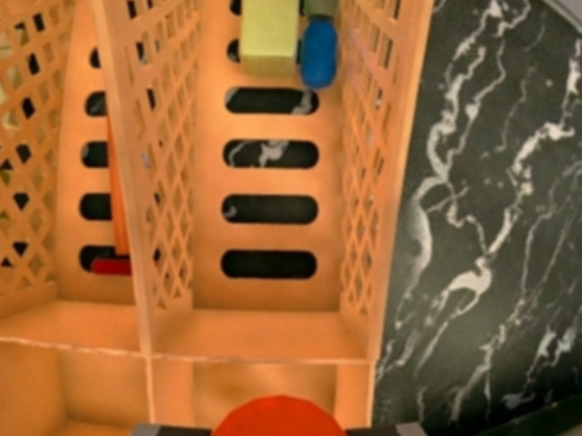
What's the camera's distance to the point at (414,367)?
a: 46.7 inches
b: 15.4 inches
c: 8.8 inches
d: 26.8 inches
c
What's the camera's distance to the point at (159,353)?
a: 5.5 inches
b: 2.8 inches
a
What's the camera's distance to the point at (366,59)?
a: 38.8 inches
b: 21.0 inches
c: 11.3 inches
d: 6.1 inches
d
What's the camera's distance to the point at (399,53)?
a: 7.1 inches
b: 4.5 inches
b
What's the camera's distance to the point at (61,386)?
a: 8.2 inches
b: 4.0 inches
c: 5.7 inches
d: 11.8 inches
a
What's the camera's distance to the point at (575,10)?
a: 4.8 inches
b: 10.0 inches
c: 20.9 inches
b
What's the depth to the point at (132,165)?
a: 1.6 inches
b: 4.6 inches
c: 7.9 inches
d: 2.7 inches
b
